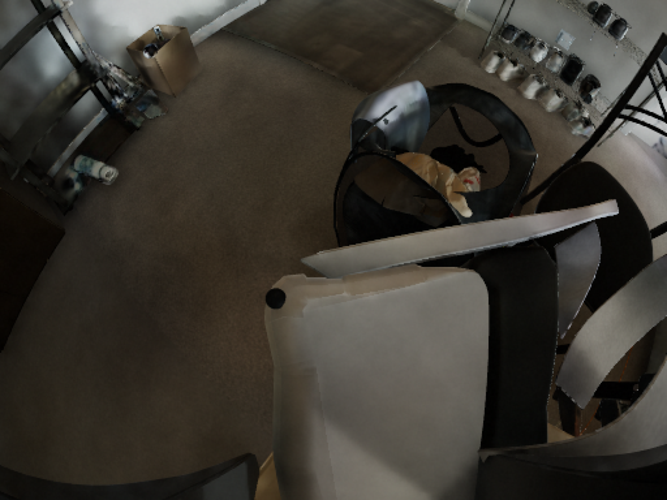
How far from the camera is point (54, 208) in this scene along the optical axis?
43.19 inches

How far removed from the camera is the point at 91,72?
865mm

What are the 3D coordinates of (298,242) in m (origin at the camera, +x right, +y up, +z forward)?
(-0.119, 0.025, 1.057)

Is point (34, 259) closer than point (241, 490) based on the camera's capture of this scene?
No

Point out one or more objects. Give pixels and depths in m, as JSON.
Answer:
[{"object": "cloth", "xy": [414, 117], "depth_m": 0.629}, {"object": "tall shelves", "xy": [121, 116], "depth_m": 1.216}, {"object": "tennis shoe", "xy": [539, 86], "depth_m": 1.262}, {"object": "open carton", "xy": [154, 65], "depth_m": 1.110}, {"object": "white shoe", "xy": [490, 65], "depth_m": 1.370}]

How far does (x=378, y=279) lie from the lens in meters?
0.09

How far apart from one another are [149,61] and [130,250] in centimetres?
91.2

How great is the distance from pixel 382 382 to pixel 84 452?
145.3 cm

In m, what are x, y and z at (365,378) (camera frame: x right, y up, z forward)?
(0.009, -0.035, 0.079)

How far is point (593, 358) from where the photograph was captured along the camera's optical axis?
0.399 feet

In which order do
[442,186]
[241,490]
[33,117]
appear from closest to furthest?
[241,490], [442,186], [33,117]

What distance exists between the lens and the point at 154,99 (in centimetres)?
129.2

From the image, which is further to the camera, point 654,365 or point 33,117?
point 33,117

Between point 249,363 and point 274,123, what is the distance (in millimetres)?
966

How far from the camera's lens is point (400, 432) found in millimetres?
74

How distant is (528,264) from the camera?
10.0cm

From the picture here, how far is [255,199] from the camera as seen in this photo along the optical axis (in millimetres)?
1109

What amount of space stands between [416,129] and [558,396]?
2.006ft
